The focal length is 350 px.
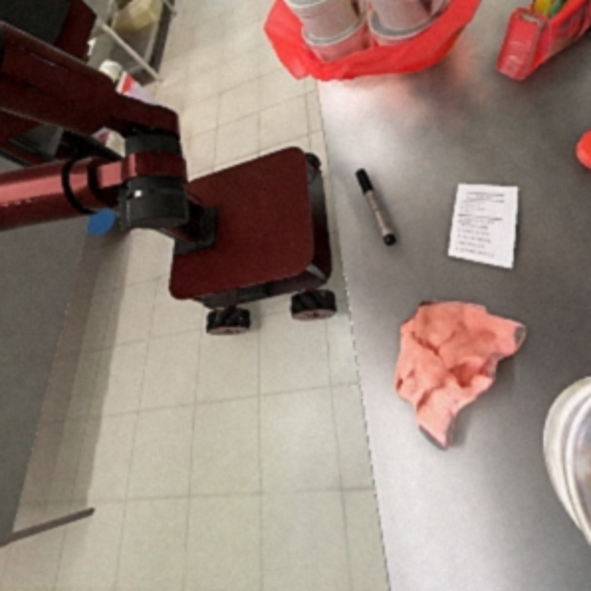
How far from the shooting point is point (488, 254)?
1.411 ft

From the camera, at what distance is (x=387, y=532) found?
450 mm

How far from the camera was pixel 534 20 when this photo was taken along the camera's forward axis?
370 millimetres

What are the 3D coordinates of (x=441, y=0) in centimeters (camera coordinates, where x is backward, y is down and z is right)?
(-43.6, -48.4, 24.2)

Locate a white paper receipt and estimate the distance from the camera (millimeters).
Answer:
(476, 240), 435 millimeters

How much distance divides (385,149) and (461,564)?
1.724ft

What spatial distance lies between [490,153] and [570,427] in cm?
37.6

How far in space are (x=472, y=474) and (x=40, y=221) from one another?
58.1 centimetres

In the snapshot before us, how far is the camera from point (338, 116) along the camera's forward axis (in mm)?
591

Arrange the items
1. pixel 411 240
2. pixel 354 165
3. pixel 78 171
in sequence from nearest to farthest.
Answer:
1. pixel 78 171
2. pixel 411 240
3. pixel 354 165

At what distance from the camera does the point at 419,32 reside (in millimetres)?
454

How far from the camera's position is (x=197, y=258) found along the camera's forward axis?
1371 millimetres

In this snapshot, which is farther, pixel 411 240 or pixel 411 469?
pixel 411 240

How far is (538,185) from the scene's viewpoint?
0.417 m

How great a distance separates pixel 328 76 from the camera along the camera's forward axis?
565 millimetres

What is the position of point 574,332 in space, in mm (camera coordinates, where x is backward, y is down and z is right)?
(-384, 32, 324)

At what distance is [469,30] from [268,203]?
88.3 centimetres

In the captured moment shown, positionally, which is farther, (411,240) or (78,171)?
(411,240)
